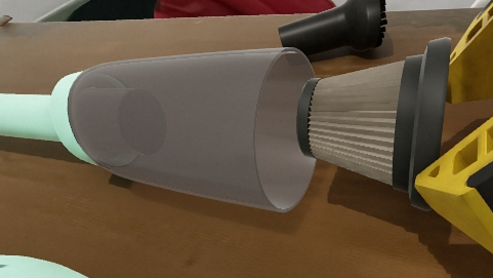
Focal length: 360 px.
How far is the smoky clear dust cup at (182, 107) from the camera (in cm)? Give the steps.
Real span ≈ 6.9 cm
Endpoints: (182, 54), (184, 192)
Apparent span = √((184 - 182)² + (192 - 54)²) = 138 px
Distance = focal length · real span / apparent span = 360 · 6.9 / 138 = 18.0 cm
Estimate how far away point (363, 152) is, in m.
0.146
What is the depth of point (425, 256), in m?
0.166
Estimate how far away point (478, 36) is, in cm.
15.9
